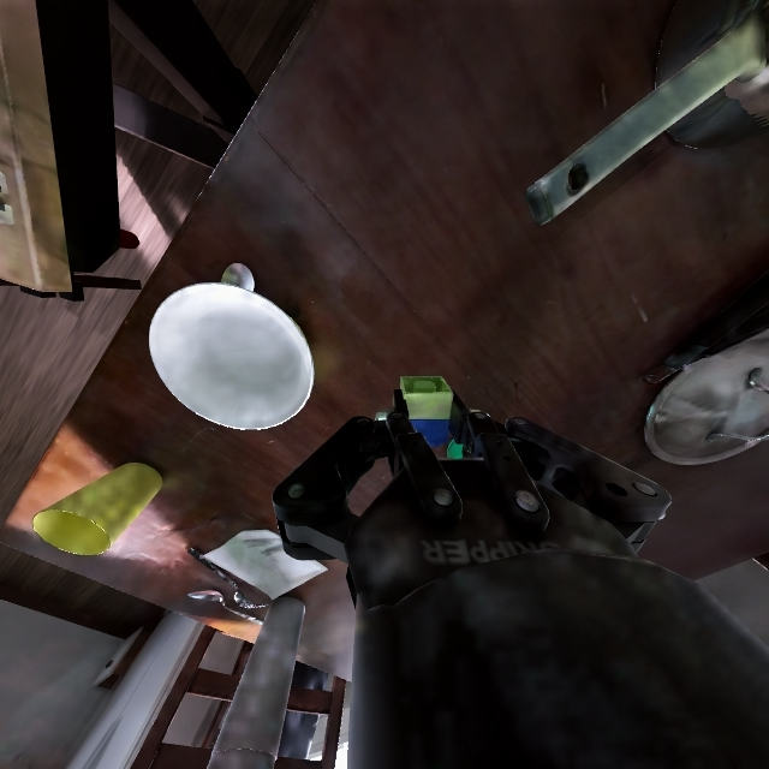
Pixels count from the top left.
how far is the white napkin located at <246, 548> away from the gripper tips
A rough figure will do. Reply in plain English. Straight-line range from the fingertips to the white napkin located at <246, 548>: 44 cm.
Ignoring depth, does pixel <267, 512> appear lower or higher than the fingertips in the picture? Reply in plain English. In the picture, pixel <267, 512> appears lower than the fingertips.
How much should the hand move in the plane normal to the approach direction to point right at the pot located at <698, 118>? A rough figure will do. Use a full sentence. The alignment correction needed for the pot located at <698, 118> in the gripper frame is 21 cm right and 19 cm up.
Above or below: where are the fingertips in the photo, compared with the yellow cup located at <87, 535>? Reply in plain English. In the photo, the fingertips are above the yellow cup located at <87, 535>.
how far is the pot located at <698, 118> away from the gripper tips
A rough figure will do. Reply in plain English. Straight-line range from the fingertips to the pot located at <698, 118>: 30 cm.
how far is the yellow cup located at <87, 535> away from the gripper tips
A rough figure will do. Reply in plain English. Straight-line range from the fingertips to the yellow cup located at <87, 535>: 45 cm.
